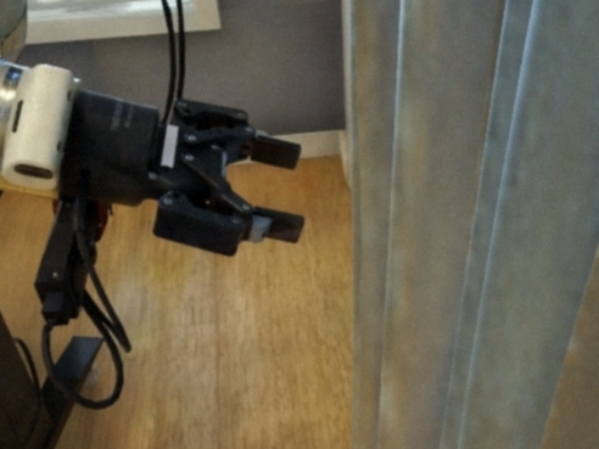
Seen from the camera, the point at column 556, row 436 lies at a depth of 0.313 m.
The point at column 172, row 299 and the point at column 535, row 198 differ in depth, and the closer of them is the point at column 535, row 198.
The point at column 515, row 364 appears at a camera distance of 0.368 m.
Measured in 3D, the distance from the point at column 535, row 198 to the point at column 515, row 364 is 0.093 m.
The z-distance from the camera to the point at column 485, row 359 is 0.387 m.
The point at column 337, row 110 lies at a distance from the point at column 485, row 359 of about 2.167 m.
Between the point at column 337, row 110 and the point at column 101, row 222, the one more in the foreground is the point at column 101, row 222.
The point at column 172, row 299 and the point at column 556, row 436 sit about 1.892 m from each other.
